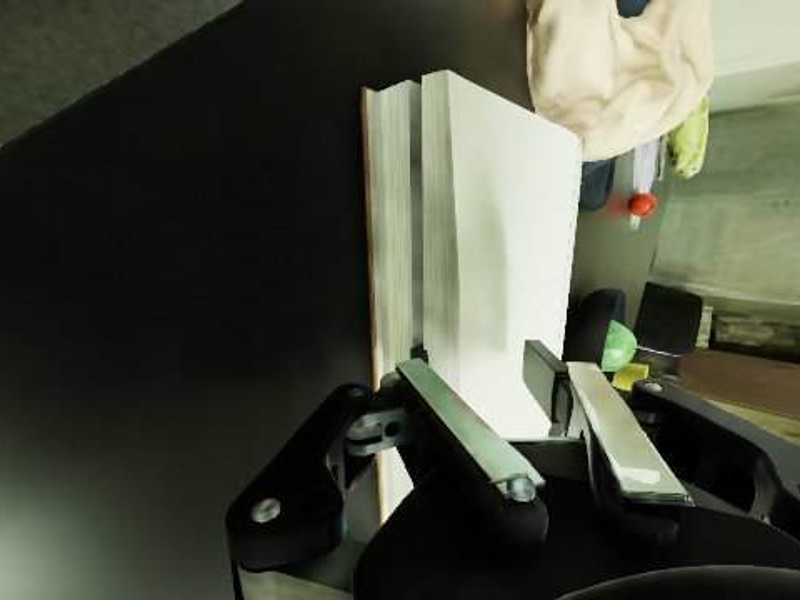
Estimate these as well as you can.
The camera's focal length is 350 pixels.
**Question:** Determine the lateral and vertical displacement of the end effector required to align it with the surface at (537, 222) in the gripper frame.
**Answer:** 0.043m right / 0.061m up

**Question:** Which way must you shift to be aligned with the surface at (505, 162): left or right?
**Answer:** right

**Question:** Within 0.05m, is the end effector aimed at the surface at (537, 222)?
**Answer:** no

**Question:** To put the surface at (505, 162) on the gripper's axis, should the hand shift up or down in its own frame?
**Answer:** up

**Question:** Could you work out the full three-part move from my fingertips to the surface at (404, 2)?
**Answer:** 0.033m left / 0.157m up / 0.027m forward

